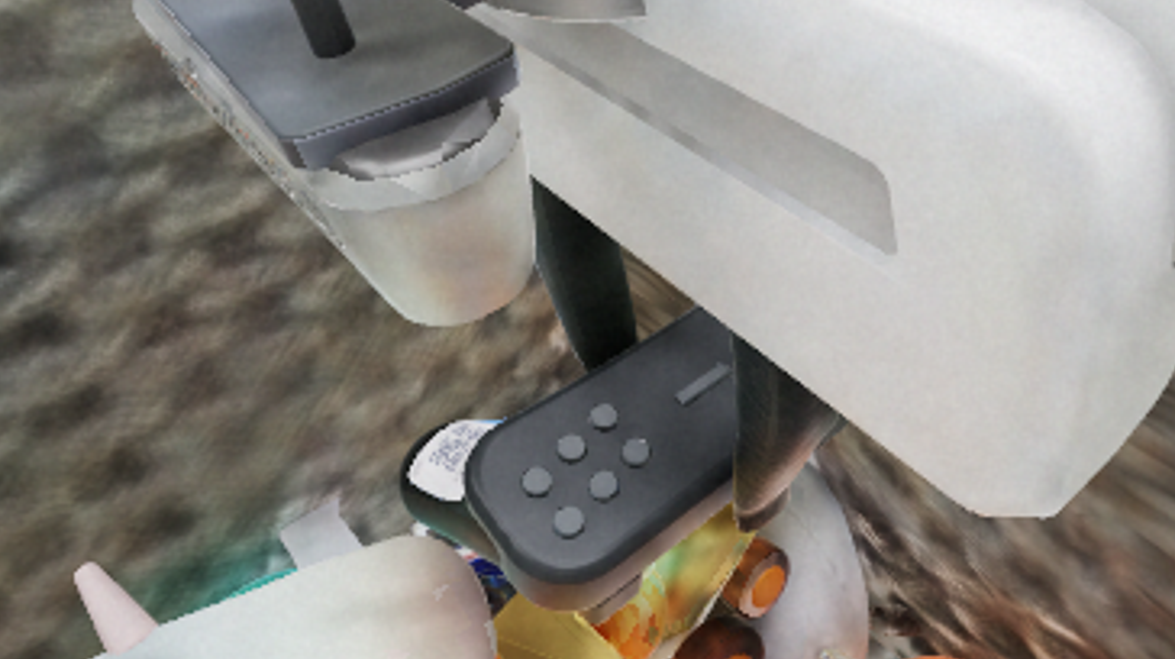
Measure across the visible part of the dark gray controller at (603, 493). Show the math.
Real span ≈ 5.4 cm
Edge pixels: (555, 393), (642, 574)
Span in pixels = sqrt((642 - 555)^2 + (574 - 393)^2) = 201 px
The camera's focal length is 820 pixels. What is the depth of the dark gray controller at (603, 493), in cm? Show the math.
Depth = focal length * real span / span in pixels = 820 * 5.4 / 201 = 22.0 cm
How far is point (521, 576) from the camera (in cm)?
20.5
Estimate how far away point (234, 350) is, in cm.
29.5
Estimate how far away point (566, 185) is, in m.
0.170
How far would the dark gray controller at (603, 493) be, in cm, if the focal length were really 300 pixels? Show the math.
Depth = focal length * real span / span in pixels = 300 * 5.4 / 201 = 8.1 cm
